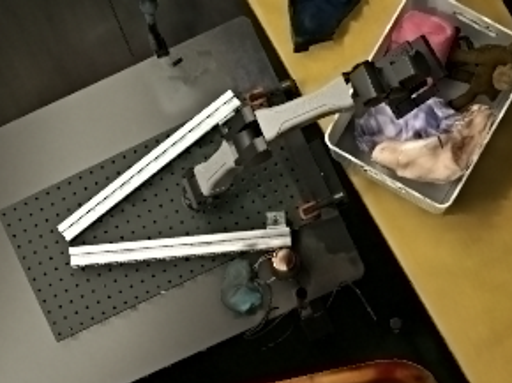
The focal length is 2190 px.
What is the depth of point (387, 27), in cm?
442.1
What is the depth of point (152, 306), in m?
4.568
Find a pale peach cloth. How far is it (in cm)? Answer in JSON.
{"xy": [451, 154], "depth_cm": 444.2}
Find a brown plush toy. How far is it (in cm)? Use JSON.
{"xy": [496, 76], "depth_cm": 442.6}
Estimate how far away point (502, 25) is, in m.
4.566
